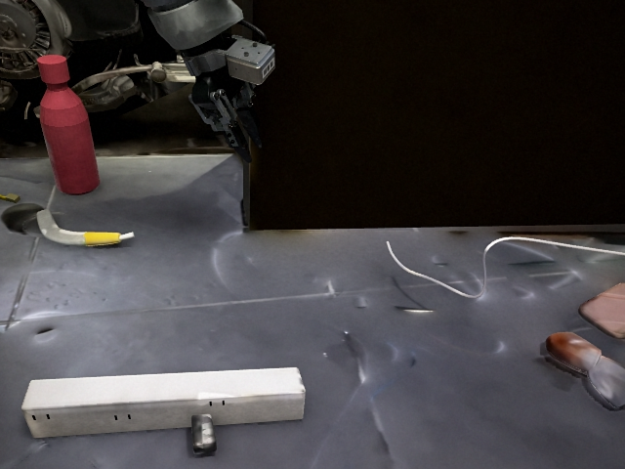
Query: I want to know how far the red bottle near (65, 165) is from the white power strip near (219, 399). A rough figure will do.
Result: That's roughly 51 cm.
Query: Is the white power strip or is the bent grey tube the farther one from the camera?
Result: The bent grey tube is further.
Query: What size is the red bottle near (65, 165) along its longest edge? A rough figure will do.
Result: 18 cm, roughly.
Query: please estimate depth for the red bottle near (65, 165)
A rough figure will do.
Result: The camera is 85 cm from the red bottle near (65, 165).
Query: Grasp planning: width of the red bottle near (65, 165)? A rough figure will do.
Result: Somewhere near 7 cm.
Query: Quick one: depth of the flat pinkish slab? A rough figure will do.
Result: About 77 cm from the camera.
